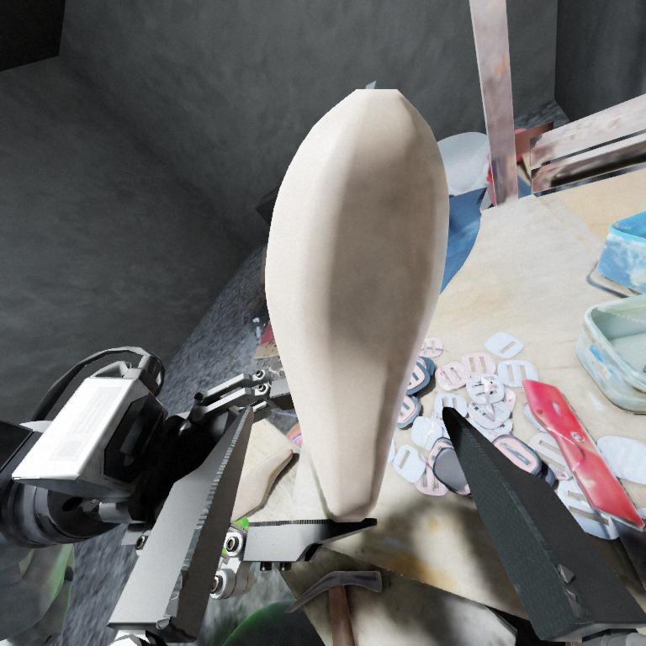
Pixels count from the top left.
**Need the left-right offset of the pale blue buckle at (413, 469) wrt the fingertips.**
Right by 115mm.

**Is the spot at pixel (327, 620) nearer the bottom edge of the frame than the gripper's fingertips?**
Yes.

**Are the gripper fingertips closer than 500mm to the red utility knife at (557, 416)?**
Yes.

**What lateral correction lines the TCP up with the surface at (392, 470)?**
Right by 91mm.

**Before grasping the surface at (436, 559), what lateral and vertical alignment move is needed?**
Right by 119mm and down by 288mm.

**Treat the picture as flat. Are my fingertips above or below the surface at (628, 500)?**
Above.

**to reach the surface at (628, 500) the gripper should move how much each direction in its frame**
Right by 269mm, down by 166mm and forward by 28mm.

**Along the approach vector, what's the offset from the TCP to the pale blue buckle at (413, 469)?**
Around 104mm.

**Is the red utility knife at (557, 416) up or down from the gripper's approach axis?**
Down.

